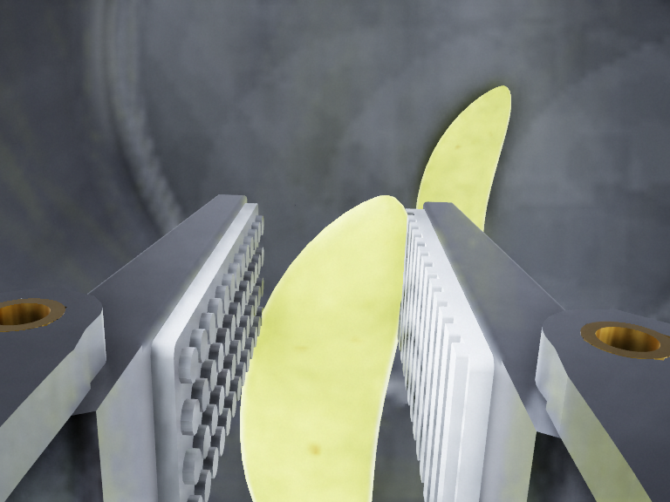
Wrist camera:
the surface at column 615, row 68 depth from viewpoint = 20.0 cm
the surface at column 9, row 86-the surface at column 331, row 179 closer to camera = the surface at column 9, row 86
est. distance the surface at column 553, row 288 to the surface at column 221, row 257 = 18.0 cm
